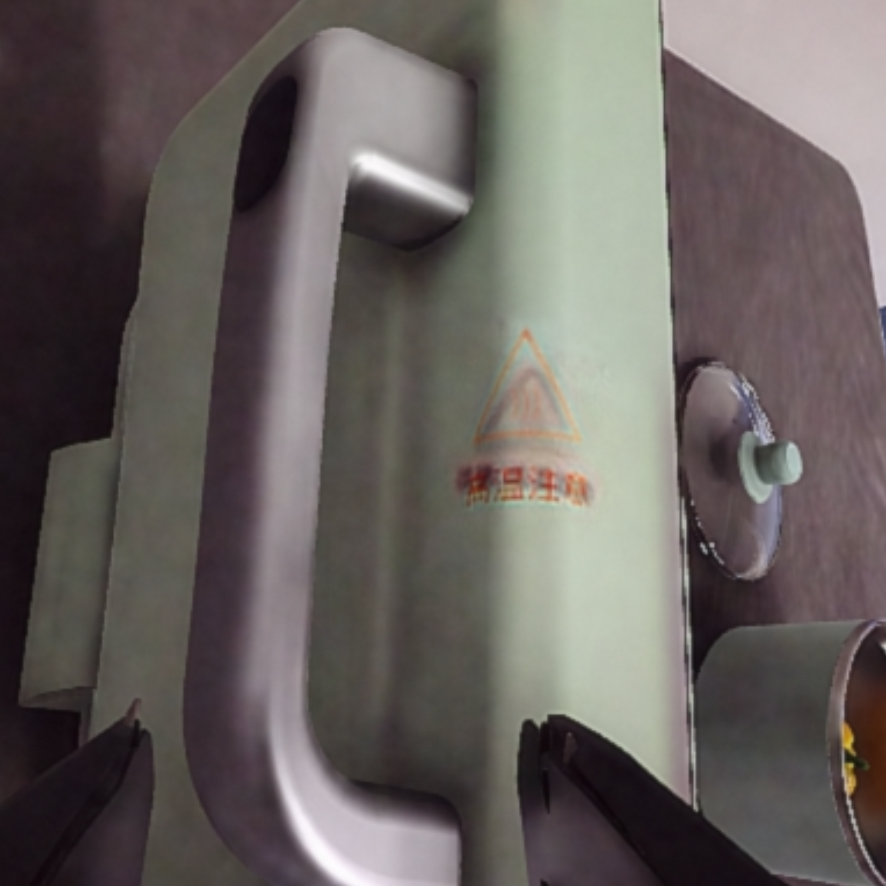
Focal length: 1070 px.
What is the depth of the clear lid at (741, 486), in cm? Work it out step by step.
Actual size ≈ 15.4 cm
Edges: (737, 371), (745, 581)
Size in the image = √((745 - 737)² + (581 - 371)²) = 210 px
Depth = focal length · actual size / size in the image = 1070 · 15.4 / 210 = 78.5 cm
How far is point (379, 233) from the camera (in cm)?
19.0
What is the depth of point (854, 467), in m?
0.956
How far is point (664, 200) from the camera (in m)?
0.190
